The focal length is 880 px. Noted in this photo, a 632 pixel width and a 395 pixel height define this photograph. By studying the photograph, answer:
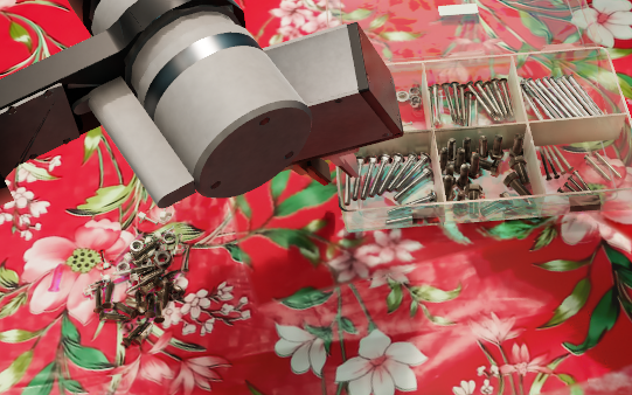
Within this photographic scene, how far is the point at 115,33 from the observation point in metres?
0.351

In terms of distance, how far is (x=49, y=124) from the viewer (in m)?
0.355

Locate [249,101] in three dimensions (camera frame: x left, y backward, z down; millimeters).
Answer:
(25, -329, -36)

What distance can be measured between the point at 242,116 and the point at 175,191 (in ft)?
0.129

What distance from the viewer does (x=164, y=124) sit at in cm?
34.4

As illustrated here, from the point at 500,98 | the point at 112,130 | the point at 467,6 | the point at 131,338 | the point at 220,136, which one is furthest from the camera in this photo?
the point at 467,6

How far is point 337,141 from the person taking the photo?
0.550m

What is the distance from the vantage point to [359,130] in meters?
0.537

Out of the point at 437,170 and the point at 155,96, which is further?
the point at 437,170

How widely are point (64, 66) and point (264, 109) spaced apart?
82 millimetres

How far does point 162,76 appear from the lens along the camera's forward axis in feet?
1.121

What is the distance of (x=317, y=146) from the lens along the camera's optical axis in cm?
55.3

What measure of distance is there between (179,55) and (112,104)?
35 mm

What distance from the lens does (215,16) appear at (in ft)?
1.172

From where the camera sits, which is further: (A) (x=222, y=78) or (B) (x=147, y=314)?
(B) (x=147, y=314)

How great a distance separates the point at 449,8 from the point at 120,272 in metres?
0.381

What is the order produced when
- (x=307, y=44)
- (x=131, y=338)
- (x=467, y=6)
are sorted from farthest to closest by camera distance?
(x=467, y=6)
(x=131, y=338)
(x=307, y=44)

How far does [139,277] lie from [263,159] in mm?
346

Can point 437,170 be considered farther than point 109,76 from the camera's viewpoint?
Yes

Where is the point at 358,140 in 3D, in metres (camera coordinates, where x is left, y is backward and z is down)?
(-0.027, -0.553, -0.036)

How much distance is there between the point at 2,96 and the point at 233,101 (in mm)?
88

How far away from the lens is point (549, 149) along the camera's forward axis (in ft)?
2.339

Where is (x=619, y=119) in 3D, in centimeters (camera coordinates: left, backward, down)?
(-24.4, -69.6, -6.2)
